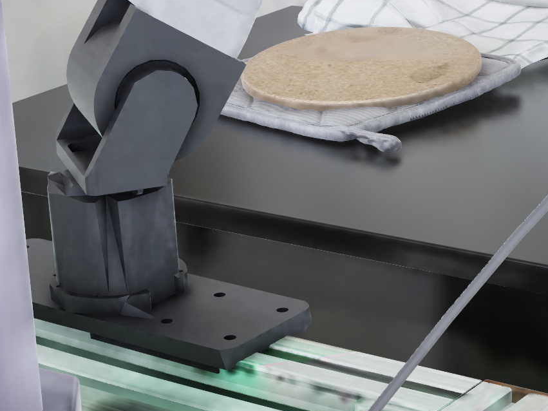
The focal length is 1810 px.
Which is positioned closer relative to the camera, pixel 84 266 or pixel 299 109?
pixel 84 266

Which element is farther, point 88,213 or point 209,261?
point 209,261

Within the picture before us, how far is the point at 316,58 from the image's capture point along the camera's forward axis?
1398mm

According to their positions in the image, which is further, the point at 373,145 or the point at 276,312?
the point at 373,145

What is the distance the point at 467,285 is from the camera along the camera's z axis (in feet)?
3.49

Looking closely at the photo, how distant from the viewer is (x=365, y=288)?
43.75 inches

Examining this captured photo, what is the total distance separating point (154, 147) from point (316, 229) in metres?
0.26

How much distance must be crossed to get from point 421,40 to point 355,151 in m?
0.21

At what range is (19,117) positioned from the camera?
4.487 ft

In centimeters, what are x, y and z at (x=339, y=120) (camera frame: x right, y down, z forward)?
(4.6, -6.0, 127.3)

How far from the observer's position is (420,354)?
560 mm

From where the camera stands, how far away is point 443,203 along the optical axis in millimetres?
1125

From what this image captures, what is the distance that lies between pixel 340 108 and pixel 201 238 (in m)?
0.18

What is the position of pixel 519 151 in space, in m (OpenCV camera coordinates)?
(0.166, -0.037, 1.221)

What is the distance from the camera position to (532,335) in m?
1.05

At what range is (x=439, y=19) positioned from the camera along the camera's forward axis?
150.9 centimetres

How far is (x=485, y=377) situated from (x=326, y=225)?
0.13 metres
